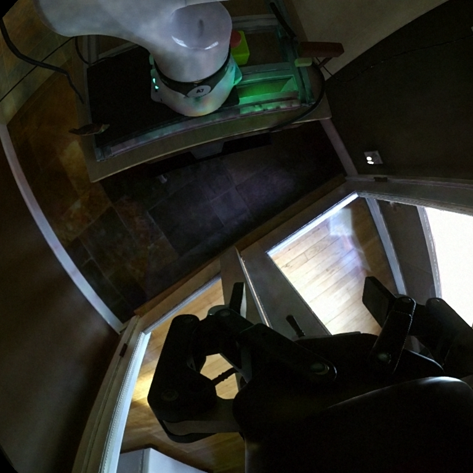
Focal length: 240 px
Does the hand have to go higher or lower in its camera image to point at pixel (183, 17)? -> Up
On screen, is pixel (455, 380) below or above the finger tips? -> Below
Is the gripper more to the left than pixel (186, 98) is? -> No
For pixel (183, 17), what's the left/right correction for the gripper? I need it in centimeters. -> Left by 11.1cm
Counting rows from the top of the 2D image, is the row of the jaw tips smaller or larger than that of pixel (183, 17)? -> Larger
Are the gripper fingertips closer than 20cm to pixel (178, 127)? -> No
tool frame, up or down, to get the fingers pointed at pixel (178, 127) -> Up
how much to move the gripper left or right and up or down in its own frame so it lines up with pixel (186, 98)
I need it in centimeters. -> Left by 15.5cm, up by 21.7cm
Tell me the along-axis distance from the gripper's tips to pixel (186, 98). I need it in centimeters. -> About 22.8cm
